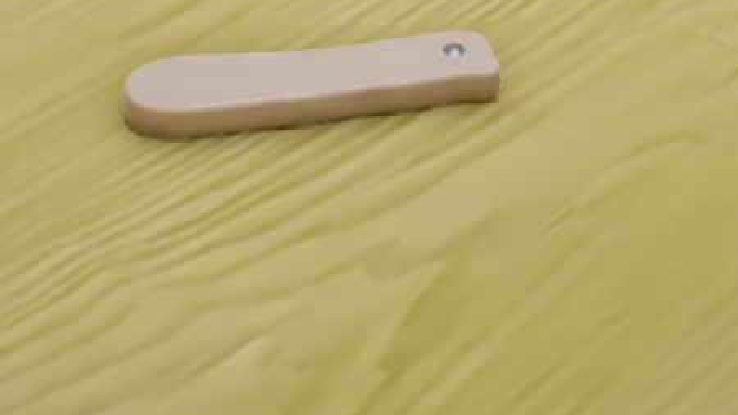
1. Estimate depth: the pink folding knife at column 153, row 95. (in inches) No need to be exact. Reply in plain English.
The pink folding knife at column 153, row 95 is at a depth of 43 inches.
2. Between the point at column 602, row 155 and the point at column 113, row 151, what's the distance, in inches? No need to be exact. Reply in plain English.
The straight-line distance between the point at column 602, row 155 and the point at column 113, row 151 is 5 inches.
3. quick q: the point at column 528, row 82 under 20 inches from the cam?
no
4. Now find how far the point at column 205, row 360 is from the point at column 420, row 133. (in inches) No need to be exact. Reply in plain English.
The vector from the point at column 420, row 133 to the point at column 205, row 360 has a length of 4 inches.
5. Depth reading at the point at column 279, row 143, in inches? No need to be exact. Reply in plain English.
The point at column 279, row 143 appears at a camera distance of 43 inches.
6. Could you estimate how far the point at column 602, row 155 is from the camera, in inches? No need to be exact. Reply in plain English.
Seen from the camera, the point at column 602, row 155 lies at a depth of 43 inches.
